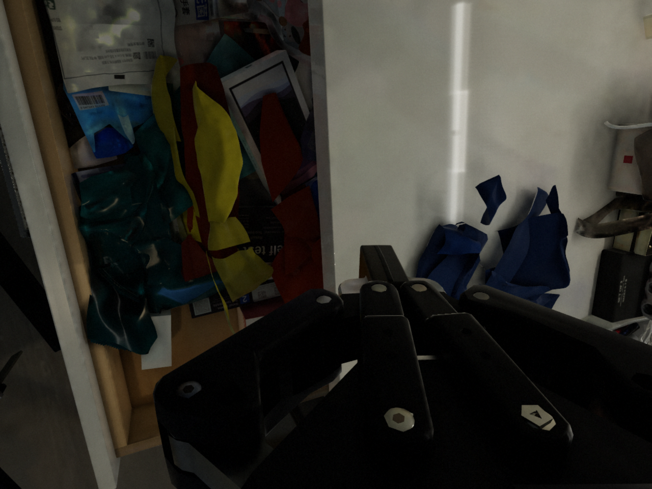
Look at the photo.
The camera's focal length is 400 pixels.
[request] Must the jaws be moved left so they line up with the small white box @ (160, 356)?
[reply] Yep.
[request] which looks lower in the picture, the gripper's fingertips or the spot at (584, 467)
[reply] The spot at (584, 467) is lower in the picture.
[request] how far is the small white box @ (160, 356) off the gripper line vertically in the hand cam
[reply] Roughly 26.0 centimetres down.
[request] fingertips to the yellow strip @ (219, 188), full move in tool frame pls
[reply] The gripper should go 12.4 centimetres left, 3.3 centimetres down and 27.5 centimetres forward.
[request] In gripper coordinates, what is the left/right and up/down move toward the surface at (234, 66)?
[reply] Aligning the claw with the surface at (234, 66) in the gripper's frame takes 11.7 centimetres left and 9.2 centimetres up.
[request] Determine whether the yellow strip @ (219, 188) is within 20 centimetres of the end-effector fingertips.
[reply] Nope.
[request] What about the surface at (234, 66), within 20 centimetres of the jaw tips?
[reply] Nope.
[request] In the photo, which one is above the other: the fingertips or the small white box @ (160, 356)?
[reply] The fingertips appear above the small white box @ (160, 356) in the photo.
